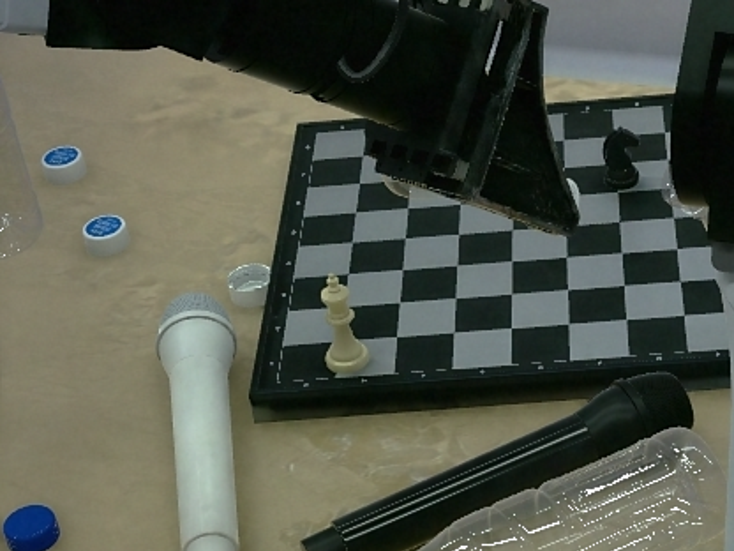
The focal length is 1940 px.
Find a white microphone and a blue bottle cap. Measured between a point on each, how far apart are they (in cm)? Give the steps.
White microphone: pixel (205, 422), depth: about 112.1 cm
Blue bottle cap: pixel (18, 532), depth: about 109.5 cm
Difference in the image plane: about 11.8 cm
Depth difference = 112.1 - 109.5 = 2.6 cm
Straight-line distance = sqrt(difference in the image plane^2 + depth difference^2) = sqrt(11.8^2 + 2.6^2) = 12.1 cm
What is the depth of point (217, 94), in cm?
149.3
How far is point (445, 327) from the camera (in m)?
1.199
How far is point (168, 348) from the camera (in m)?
1.177
